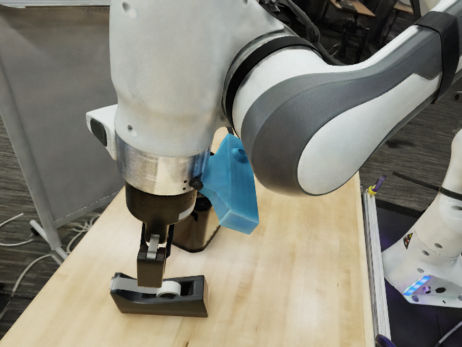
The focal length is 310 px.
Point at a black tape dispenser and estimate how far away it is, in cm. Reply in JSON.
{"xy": [189, 289], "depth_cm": 54.0}
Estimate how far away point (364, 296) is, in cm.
66.0
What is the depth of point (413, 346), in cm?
63.9
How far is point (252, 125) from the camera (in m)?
0.217
